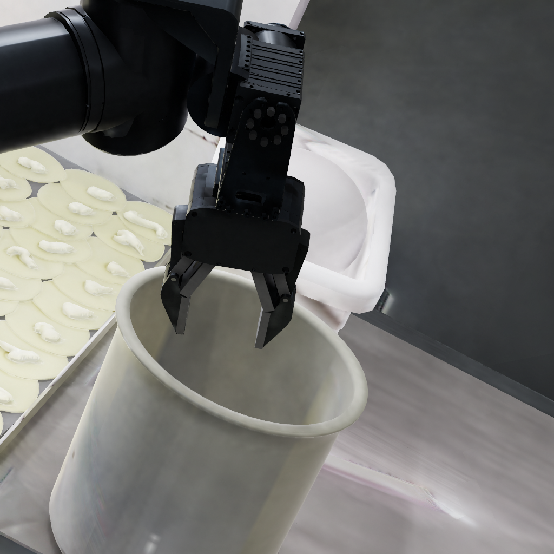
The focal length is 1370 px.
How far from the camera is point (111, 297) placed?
1.405 meters

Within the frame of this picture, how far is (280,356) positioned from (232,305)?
2.28 inches

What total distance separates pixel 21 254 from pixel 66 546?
0.429 m

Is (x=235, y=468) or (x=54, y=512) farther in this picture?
(x=54, y=512)

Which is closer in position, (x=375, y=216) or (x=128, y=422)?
(x=128, y=422)

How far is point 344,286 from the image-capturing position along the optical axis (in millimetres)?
1205

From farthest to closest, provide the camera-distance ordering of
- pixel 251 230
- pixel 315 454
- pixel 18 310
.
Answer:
1. pixel 18 310
2. pixel 315 454
3. pixel 251 230

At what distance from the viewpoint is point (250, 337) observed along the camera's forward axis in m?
1.126

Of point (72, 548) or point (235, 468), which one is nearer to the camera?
point (235, 468)

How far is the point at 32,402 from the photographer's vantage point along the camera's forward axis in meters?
1.213

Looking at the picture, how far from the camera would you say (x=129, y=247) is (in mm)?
1505

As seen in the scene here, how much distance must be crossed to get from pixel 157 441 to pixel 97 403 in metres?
0.073

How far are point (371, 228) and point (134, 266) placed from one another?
27.8 centimetres

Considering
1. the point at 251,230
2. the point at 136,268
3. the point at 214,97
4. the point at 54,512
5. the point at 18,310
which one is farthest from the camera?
the point at 136,268

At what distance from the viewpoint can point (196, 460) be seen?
3.178 ft

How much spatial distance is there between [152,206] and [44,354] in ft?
1.208

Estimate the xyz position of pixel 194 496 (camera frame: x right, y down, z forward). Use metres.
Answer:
(-0.059, 0.158, 0.983)

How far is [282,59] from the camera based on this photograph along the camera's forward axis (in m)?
0.877

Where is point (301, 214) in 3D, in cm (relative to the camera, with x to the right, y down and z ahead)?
(1.7, -4.3, 94.5)

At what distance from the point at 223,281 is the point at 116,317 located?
0.134 m

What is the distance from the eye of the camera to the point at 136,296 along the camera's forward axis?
1041 millimetres

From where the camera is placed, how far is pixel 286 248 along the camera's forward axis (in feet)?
3.085

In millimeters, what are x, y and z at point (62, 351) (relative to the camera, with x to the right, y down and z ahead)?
(-202, 70, 1293)
